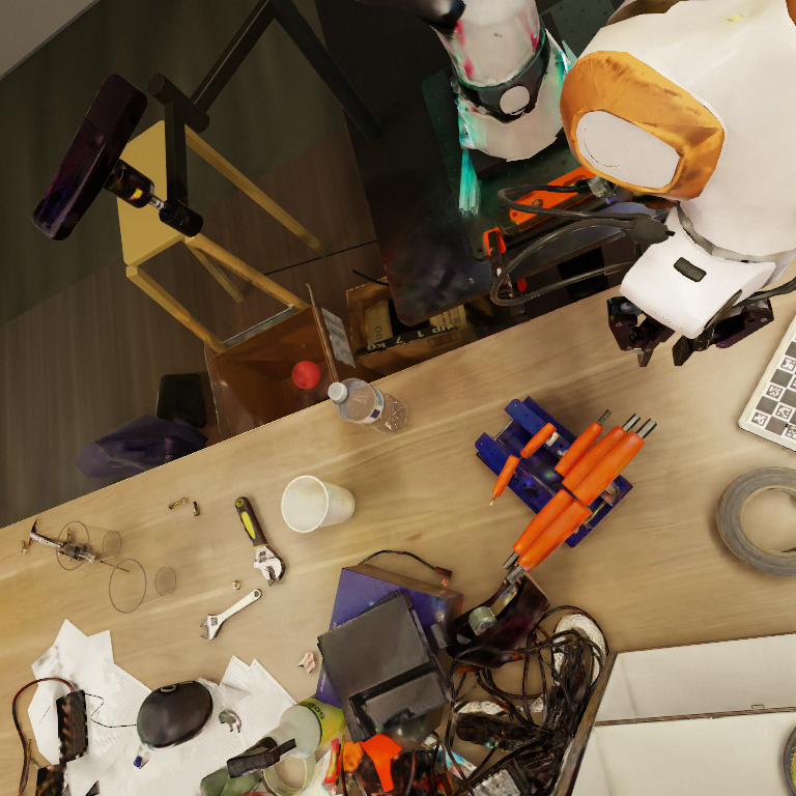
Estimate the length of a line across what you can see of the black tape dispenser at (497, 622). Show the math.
Real span ≈ 14.7 cm
Edges: (460, 661), (536, 584)
Span in the image = √((536 - 460)² + (661 - 584)²) = 108 px
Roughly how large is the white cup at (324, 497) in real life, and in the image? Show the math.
Real span ≈ 12.2 cm
Edges: (282, 510), (349, 491)
Span in the image = √((349 - 282)² + (510 - 491)²) = 70 px
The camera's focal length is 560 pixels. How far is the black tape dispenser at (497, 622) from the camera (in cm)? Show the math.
Distance = focal length × real span / span in the image = 560 × 14.7 / 108 = 76.2 cm
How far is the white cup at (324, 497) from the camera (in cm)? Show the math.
Distance = focal length × real span / span in the image = 560 × 12.2 / 70 = 97.6 cm
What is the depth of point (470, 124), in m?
0.79
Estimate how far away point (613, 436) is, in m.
0.61
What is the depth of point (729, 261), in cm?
37.3
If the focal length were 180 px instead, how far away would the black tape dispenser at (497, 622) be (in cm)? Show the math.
Distance = focal length × real span / span in the image = 180 × 14.7 / 108 = 24.5 cm
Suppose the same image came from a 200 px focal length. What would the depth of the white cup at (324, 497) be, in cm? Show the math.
Distance = focal length × real span / span in the image = 200 × 12.2 / 70 = 34.9 cm
